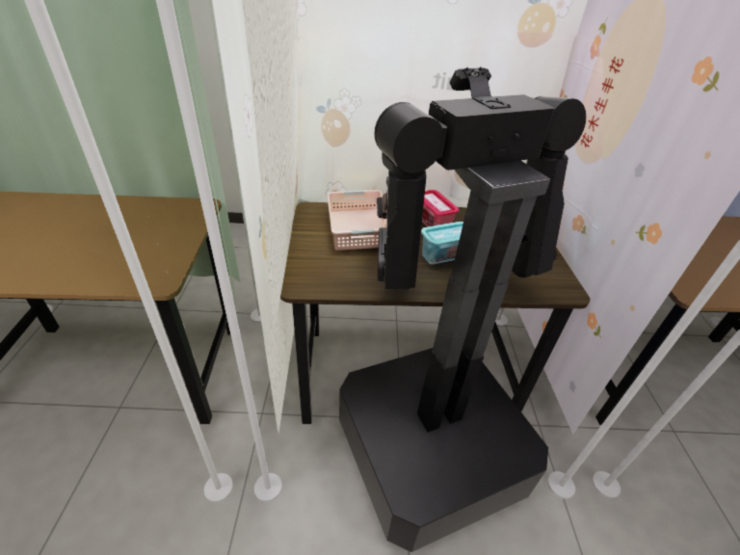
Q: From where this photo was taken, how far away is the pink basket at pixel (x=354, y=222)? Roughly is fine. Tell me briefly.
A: 1.6 m or so.
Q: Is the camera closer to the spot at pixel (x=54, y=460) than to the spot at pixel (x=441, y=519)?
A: no
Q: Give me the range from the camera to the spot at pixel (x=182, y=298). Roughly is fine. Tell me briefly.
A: 2.3 m or so.
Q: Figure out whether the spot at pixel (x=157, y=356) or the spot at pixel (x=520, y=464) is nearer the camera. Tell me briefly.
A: The spot at pixel (x=520, y=464), it seems.
